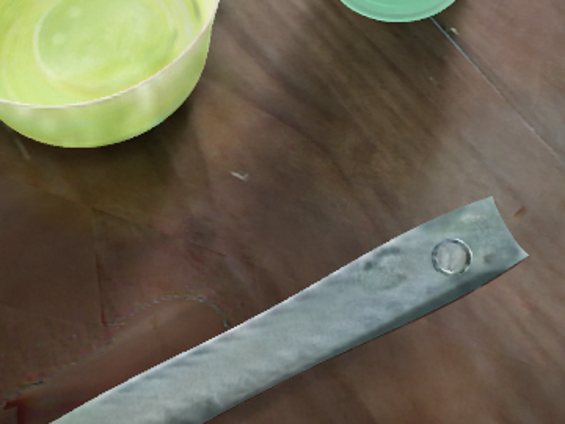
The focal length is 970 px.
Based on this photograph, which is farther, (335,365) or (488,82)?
(488,82)

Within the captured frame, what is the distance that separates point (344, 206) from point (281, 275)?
0.038 m

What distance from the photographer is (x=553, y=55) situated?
0.409 metres

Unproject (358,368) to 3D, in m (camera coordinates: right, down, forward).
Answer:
(0.027, 0.056, 0.348)

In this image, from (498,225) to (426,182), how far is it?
0.394ft

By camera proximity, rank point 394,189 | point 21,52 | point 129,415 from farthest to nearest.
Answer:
point 21,52
point 394,189
point 129,415

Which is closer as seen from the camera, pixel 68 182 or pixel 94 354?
pixel 94 354

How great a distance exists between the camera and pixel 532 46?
0.411m

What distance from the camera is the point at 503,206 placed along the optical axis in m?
0.376

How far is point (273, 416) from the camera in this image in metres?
0.341

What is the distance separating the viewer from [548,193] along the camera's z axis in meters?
0.378

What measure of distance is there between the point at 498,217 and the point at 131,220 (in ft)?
0.542

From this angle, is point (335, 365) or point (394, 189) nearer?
point (335, 365)

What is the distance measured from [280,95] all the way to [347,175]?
0.048m

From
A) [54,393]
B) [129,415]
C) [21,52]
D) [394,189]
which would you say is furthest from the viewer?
[21,52]

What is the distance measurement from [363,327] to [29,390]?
0.148 meters

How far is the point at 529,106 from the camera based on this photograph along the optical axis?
1.303ft

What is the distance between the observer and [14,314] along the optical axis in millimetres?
363

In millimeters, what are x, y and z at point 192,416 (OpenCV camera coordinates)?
(-24, 55, 262)

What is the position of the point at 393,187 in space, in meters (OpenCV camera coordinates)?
(0.044, -0.010, 0.382)

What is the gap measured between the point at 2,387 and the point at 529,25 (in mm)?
261

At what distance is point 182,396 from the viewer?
26.6 centimetres

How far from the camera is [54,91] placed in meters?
0.405
